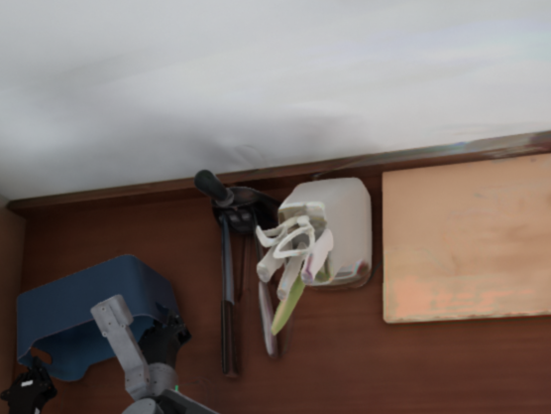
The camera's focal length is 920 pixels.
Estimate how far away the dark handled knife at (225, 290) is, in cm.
146.6
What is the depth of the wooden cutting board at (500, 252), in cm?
140.6
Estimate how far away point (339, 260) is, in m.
1.294
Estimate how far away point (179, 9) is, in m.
1.044
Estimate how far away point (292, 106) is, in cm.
127.6
